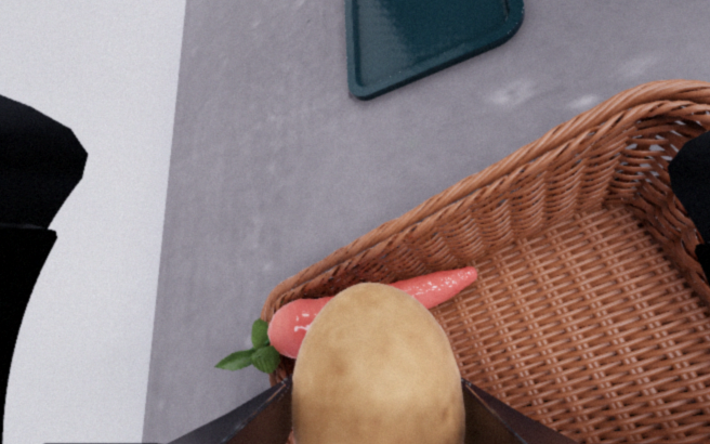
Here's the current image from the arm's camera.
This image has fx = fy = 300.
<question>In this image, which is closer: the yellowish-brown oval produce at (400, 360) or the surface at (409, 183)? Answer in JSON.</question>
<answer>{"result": "yellowish-brown oval produce at (400, 360)"}</answer>
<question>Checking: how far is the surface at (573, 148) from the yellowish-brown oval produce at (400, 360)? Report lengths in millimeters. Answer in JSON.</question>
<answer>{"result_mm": 129}</answer>
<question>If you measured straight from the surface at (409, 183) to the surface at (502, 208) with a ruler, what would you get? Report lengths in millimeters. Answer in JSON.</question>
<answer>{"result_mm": 99}</answer>
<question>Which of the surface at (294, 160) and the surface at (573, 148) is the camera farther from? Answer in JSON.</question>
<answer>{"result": "surface at (294, 160)"}</answer>
